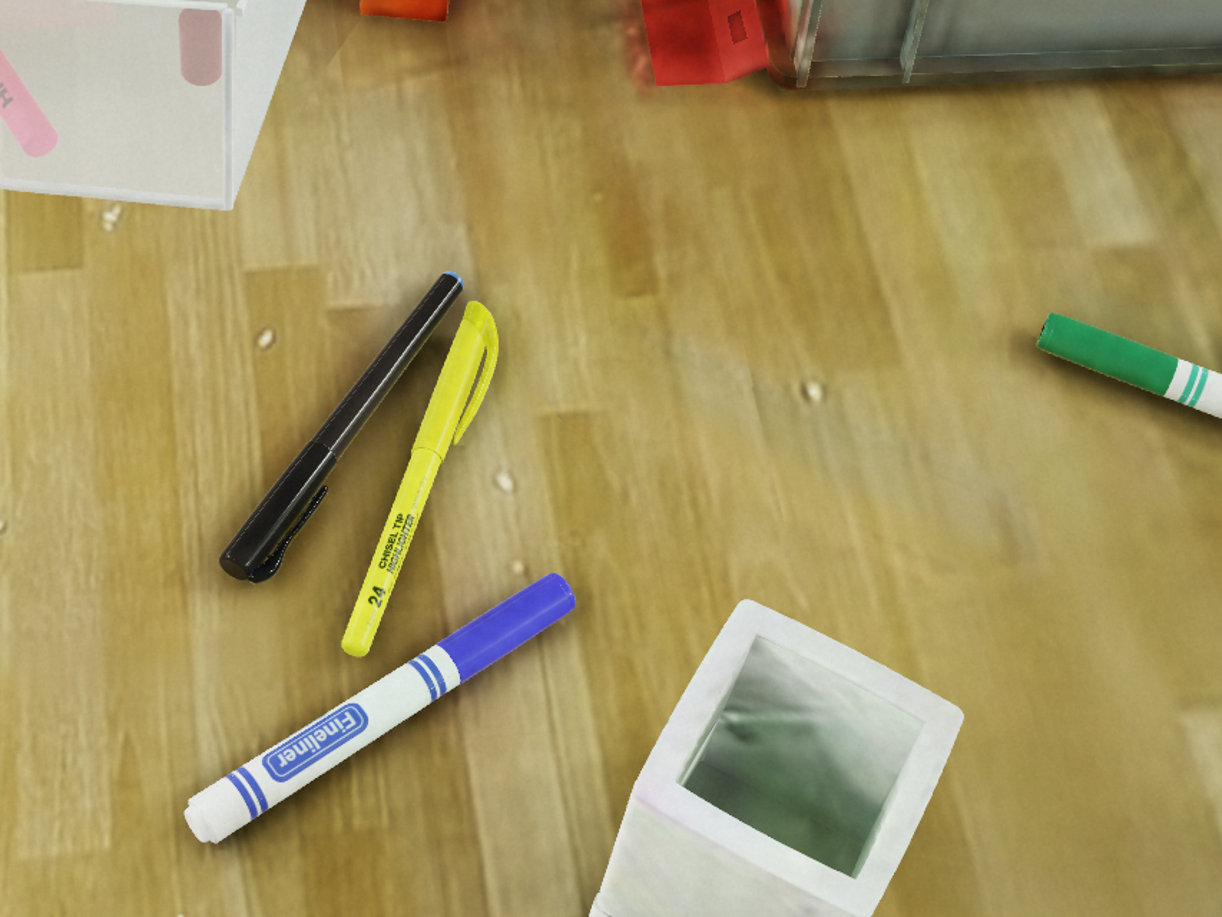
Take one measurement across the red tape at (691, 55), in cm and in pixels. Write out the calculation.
True size ≈ 4.3 cm
Edge pixels: (650, 48), (759, 22)
Size in the image = sqrt((759 - 650)^2 + (48 - 22)^2) = 112 px
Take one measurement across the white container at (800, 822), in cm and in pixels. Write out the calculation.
True size ≈ 6.8 cm
Edge pixels: (653, 749), (895, 870)
Size in the image = sqrt((895 - 653)^2 + (870 - 749)^2) = 271 px
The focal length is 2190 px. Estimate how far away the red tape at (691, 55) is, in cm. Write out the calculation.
Distance from the camera = focal length * true size / size in the image = 2190 * 4.3 / 112 = 84.1 cm
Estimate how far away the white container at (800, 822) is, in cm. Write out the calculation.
Distance from the camera = focal length * true size / size in the image = 2190 * 6.8 / 271 = 55.0 cm
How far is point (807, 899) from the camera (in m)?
0.550
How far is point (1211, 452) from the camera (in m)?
0.752
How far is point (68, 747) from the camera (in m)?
0.655
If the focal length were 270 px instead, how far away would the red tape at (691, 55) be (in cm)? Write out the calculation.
Distance from the camera = focal length * true size / size in the image = 270 * 4.3 / 112 = 10.4 cm
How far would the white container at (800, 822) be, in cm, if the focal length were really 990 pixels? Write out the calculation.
Distance from the camera = focal length * true size / size in the image = 990 * 6.8 / 271 = 24.8 cm
